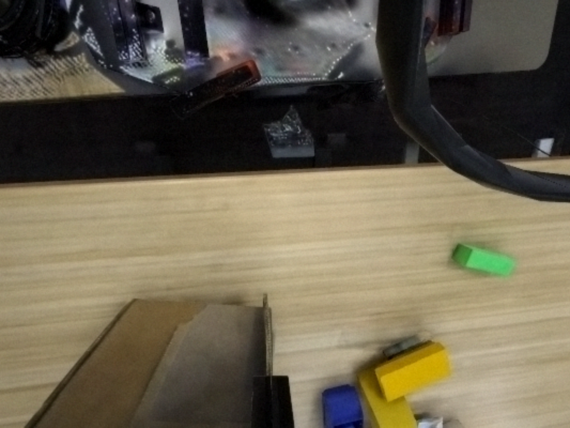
Tell me how far it is between the small green block at (484, 258) and the yellow toy brick at (430, 357). (Unit: centimeters) Answer in JSON.
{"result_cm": 9.8}
What's the depth of the yellow toy brick at (430, 357) in this frame, in centimeters? Answer in JSON.
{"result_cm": 26.8}
Depth estimate for the surface at (46, 403), please. (Unit: centimeters) Answer in JSON.
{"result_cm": 12.8}
20 cm: is the small green block at (484, 258) farther than that from the camera? Answer in JSON.
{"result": true}
Which one's further back, the surface at (133, 351) or the surface at (13, 110)? Answer in JSON.
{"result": "surface at (13, 110)"}
Checking: how far is the surface at (13, 110) from the surface at (133, 351), in centimeters? Answer in JSON.
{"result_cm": 120.2}
